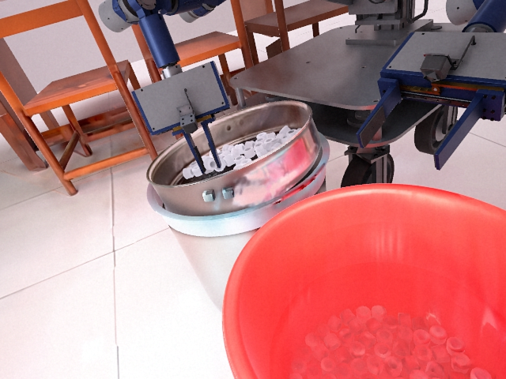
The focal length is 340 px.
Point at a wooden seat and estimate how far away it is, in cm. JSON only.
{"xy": [41, 16], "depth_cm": 106.0}
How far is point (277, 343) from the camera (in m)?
0.50
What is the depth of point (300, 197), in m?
0.55
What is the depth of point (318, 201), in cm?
49.5
